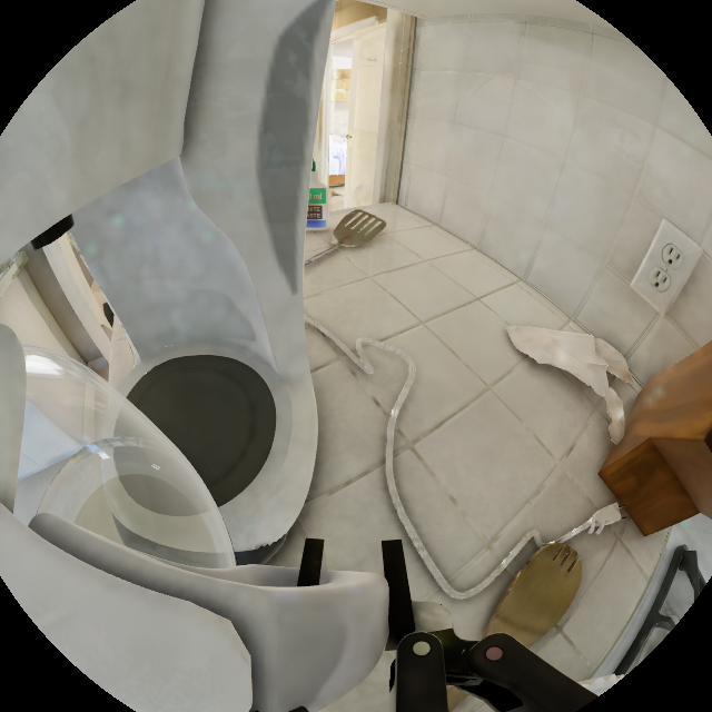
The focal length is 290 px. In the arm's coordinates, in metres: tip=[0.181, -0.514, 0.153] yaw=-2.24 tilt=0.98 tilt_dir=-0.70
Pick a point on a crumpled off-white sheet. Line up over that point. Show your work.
Crumpled off-white sheet: pixel (581, 353)
Spot straight below the gripper: (347, 560)
Gap right in the picture ~ 0.285 m
Gap up in the picture ~ 0.187 m
Picture right, in the arm's axes = (cos(yaw), sin(yaw)) = (cos(-2.24), sin(-2.24)) = (-0.620, -0.784)
Picture up, in the arm's axes = (-sin(yaw), cos(yaw)) = (0.784, -0.620)
Move = gap right * picture right + gap up * picture up = 0.285 * (-0.620, -0.784) + 0.187 * (0.784, -0.620) = (-0.030, -0.339) m
New position = tip + move = (0.181, -0.514) + (-0.030, -0.339) = (0.151, -0.853) m
Length of the move = sqrt((-0.030)**2 + (-0.339)**2) = 0.340 m
Lined up already (within 0.02 m)? 0.340 >= 0.02, so no
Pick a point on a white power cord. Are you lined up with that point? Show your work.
White power cord: pixel (610, 517)
Spot straight below the gripper: (347, 560)
Gap right in the picture ~ 0.238 m
Gap up in the picture ~ -0.007 m, after correcting for the viewing angle (in raw pixels, the point is above the landing spot)
Picture right, in the arm's axes = (cos(yaw), sin(yaw)) = (cos(-2.24), sin(-2.24)) = (-0.620, -0.784)
Picture up, in the arm's axes = (-sin(yaw), cos(yaw)) = (0.784, -0.620)
Move = gap right * picture right + gap up * picture up = 0.238 * (-0.620, -0.784) + (-0.007) * (0.784, -0.620) = (-0.153, -0.182) m
New position = tip + move = (0.181, -0.514) + (-0.153, -0.182) = (0.028, -0.696) m
Length of the move = sqrt((-0.153)**2 + (-0.182)**2) = 0.238 m
Lined up (within 0.02 m)? 0.238 >= 0.02, so no
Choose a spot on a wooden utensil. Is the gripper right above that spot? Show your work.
Wooden utensil: pixel (547, 591)
Spot straight below the gripper: (347, 560)
Gap right in the picture ~ 0.156 m
Gap up in the picture ~ -0.051 m
Picture right, in the arm's axes = (cos(yaw), sin(yaw)) = (cos(-2.24), sin(-2.24)) = (-0.620, -0.784)
Picture up, in the arm's axes = (-sin(yaw), cos(yaw)) = (0.784, -0.620)
Move = gap right * picture right + gap up * picture up = 0.156 * (-0.620, -0.784) + (-0.051) * (0.784, -0.620) = (-0.137, -0.091) m
New position = tip + move = (0.181, -0.514) + (-0.137, -0.091) = (0.044, -0.605) m
Length of the move = sqrt((-0.137)**2 + (-0.091)**2) = 0.164 m
Lined up (within 0.02 m)? 0.164 >= 0.02, so no
